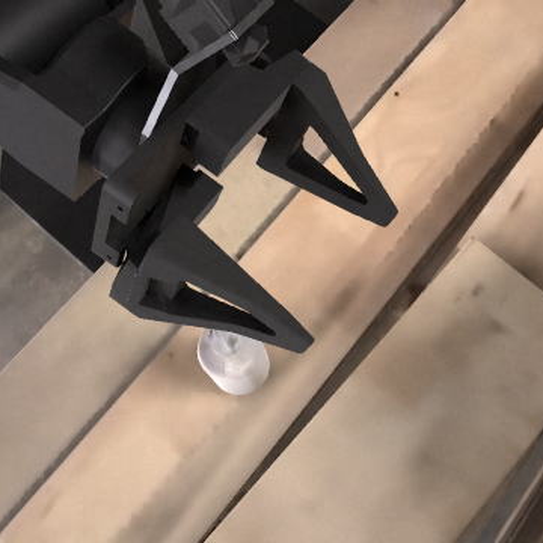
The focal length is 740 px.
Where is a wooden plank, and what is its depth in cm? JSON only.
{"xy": [453, 385], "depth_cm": 42.1}
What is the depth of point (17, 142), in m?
0.314
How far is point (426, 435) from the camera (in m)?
0.411
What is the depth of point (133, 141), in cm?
30.2
